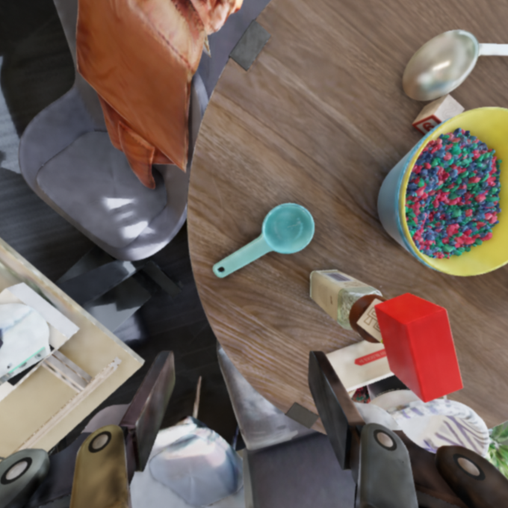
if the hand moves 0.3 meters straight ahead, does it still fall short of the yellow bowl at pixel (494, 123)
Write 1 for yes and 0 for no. 0
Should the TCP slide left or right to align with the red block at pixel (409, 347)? right
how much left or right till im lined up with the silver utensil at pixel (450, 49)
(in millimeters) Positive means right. +226
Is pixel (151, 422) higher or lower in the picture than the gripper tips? lower
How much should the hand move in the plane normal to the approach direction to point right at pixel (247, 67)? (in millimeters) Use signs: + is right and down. +9, -255
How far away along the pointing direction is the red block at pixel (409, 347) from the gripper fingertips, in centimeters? 1.3
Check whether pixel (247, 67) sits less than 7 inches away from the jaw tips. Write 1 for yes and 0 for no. 0
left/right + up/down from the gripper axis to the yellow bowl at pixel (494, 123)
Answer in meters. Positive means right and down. +0.273, -0.174
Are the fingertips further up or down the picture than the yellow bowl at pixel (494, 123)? down
